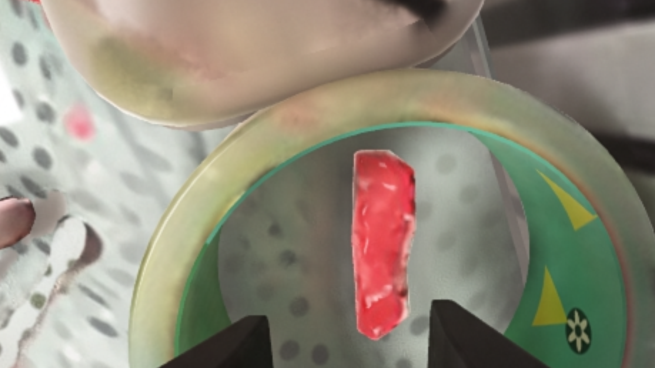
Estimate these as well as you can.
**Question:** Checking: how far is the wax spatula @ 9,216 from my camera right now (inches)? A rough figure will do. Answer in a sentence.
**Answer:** The wax spatula @ 9,216 sits about 5 in away.

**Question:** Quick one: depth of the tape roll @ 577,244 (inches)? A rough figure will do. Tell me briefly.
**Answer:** Roughly 5 in from the viewpoint.

